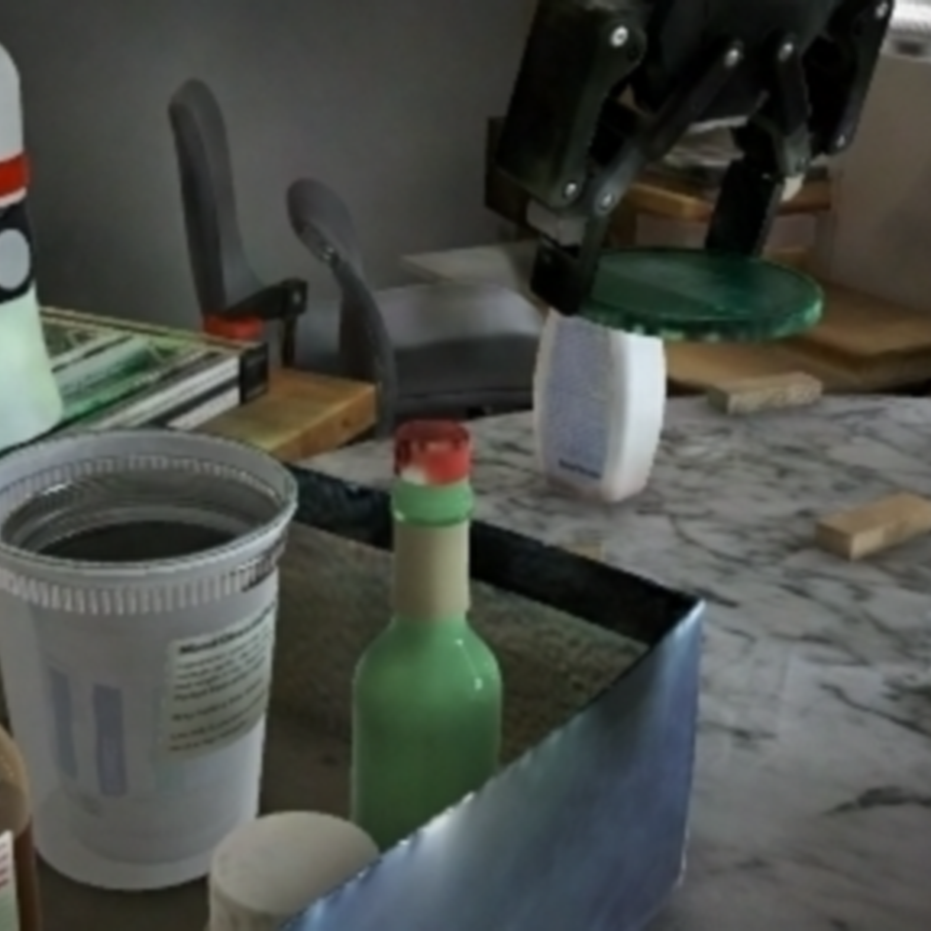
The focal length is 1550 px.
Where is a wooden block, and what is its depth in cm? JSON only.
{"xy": [783, 389], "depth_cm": 104.8}
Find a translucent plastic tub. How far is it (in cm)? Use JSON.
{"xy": [92, 670], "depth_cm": 50.9}
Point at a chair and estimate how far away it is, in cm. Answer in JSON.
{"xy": [366, 324], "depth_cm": 136.8}
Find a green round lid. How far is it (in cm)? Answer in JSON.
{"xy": [657, 276], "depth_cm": 53.0}
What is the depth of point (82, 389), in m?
1.08
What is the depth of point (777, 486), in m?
0.93
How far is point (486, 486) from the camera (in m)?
0.92
